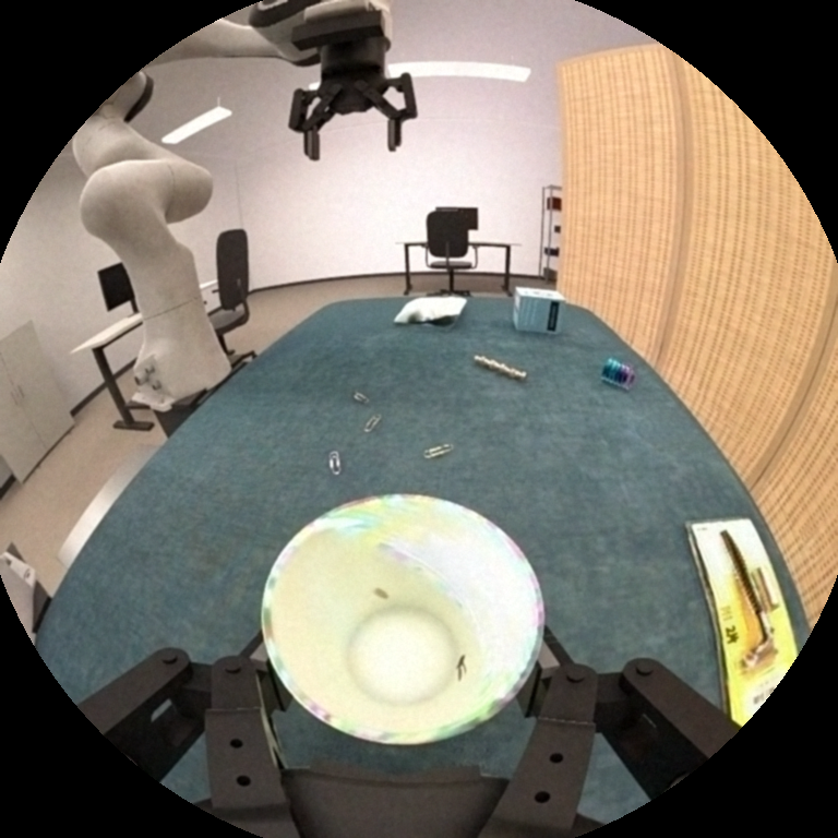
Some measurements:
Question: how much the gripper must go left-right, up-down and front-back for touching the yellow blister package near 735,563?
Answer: Right 25.6 cm, down 3.3 cm, forward 3.9 cm

